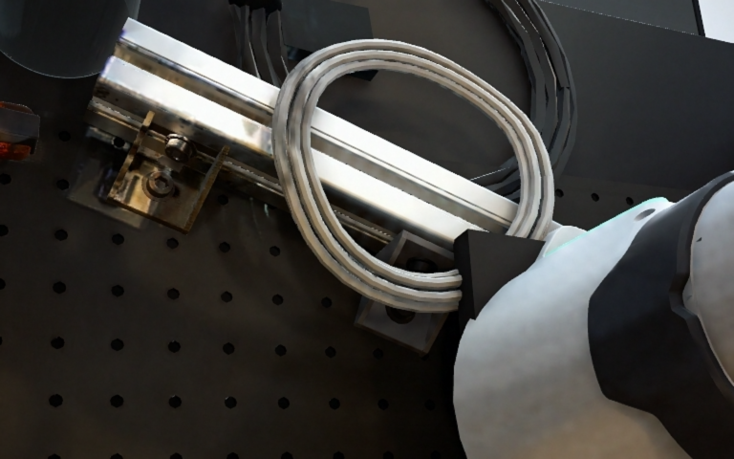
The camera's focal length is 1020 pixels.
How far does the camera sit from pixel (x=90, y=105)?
47.2 centimeters
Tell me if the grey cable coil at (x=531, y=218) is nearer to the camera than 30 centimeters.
no
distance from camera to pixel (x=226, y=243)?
49.2 centimeters
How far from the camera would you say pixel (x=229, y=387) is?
46.2 centimeters
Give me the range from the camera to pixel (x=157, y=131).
47.9 centimeters
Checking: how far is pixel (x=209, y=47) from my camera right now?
54.4 centimeters
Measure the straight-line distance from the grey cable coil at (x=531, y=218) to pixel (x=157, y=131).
18.6 centimeters
